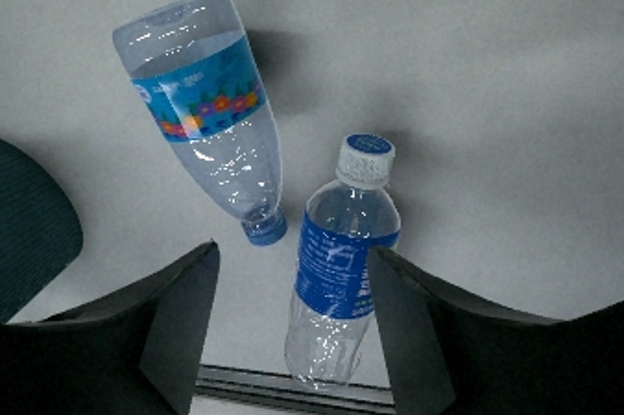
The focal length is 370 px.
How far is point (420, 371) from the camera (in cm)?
9.4
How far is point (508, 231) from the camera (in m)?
0.24
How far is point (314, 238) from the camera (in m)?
0.22
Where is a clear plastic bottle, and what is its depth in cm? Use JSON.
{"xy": [331, 366], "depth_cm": 27.3}
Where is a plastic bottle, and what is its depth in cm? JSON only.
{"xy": [174, 54], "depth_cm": 17.3}
